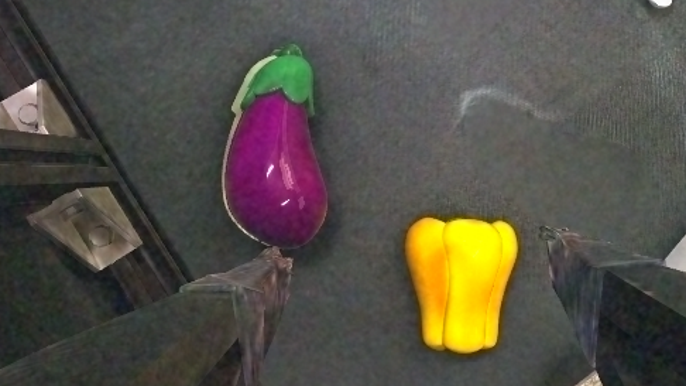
How far laterally do the gripper fingers have to travel to be aligned with the toy eggplant in inches? Return JSON. Positive means right.
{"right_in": -1.9}
Which way should you move, and how far in each direction, so you point directly at pixel (120, 23) in inches? Return JSON. Positive means right and down.
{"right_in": -4.8, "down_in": -0.7}
What is the depth gap between the gripper fingertips and the toy eggplant, along the approach direction only in inches? Return JSON.
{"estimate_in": 3.5}
Looking at this photo, what's the depth of pixel (120, 23) in inches? Return JSON.
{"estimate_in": 10.5}
